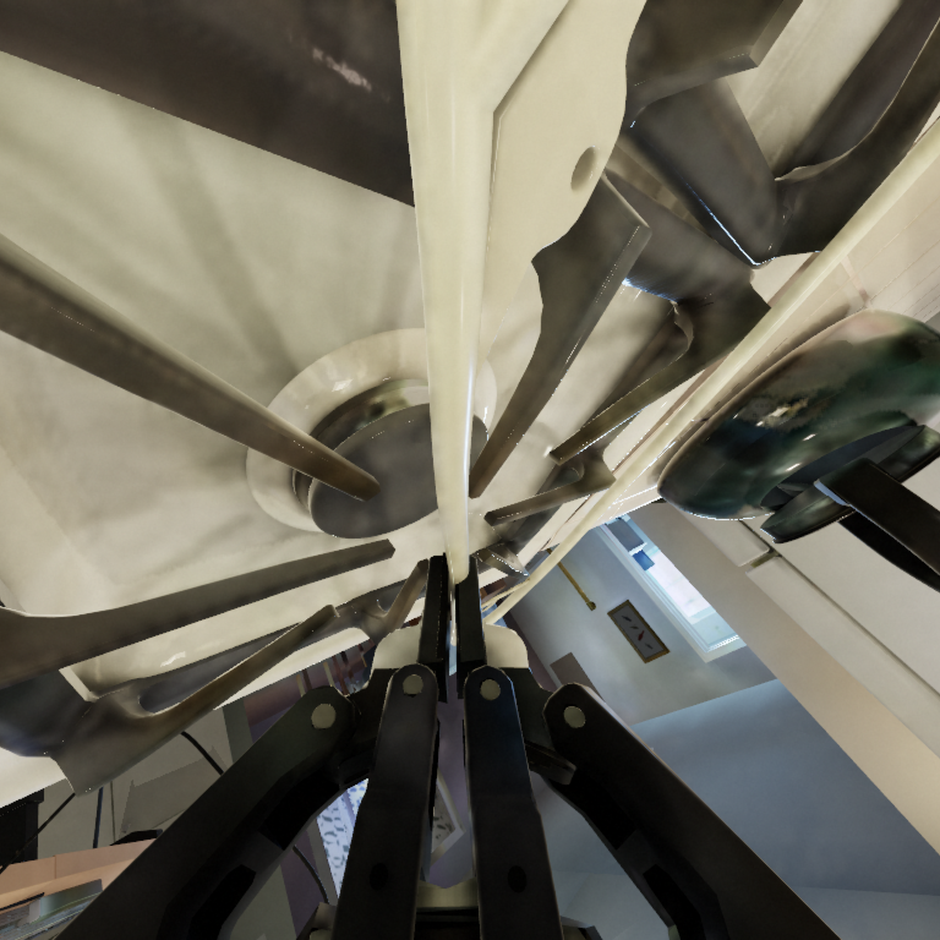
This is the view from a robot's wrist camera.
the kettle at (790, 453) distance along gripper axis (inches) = 5.4
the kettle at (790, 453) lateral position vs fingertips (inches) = right: 9.4
